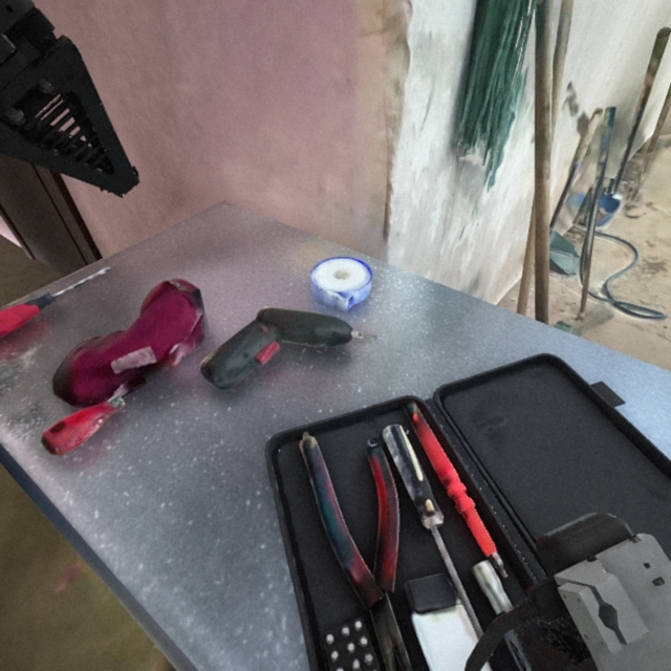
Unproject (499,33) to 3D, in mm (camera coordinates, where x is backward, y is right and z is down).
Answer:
(-538, 233, -430)

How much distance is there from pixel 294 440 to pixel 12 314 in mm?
431

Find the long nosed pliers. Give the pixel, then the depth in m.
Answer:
[361,583], 0.276 m

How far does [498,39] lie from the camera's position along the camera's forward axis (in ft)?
1.784

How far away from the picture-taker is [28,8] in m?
0.161

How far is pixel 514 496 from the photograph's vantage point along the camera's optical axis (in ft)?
1.105

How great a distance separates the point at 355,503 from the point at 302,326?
8.52 inches

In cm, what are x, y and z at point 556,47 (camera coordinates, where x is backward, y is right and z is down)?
(-77.7, 45.3, -59.1)

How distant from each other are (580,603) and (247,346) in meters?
0.372

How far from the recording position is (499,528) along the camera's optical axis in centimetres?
31.1

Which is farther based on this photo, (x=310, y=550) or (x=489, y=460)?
(x=489, y=460)

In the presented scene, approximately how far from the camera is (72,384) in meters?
0.413

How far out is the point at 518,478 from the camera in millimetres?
349

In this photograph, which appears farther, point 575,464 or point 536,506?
point 575,464

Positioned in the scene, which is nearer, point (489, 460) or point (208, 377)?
point (489, 460)

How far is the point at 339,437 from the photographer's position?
1.237ft

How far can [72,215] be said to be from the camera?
4.264ft

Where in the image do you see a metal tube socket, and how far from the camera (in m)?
(494, 594), 0.274 m

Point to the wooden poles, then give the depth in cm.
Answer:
(546, 107), 60.2 cm

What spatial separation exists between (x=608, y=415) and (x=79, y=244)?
5.743 ft
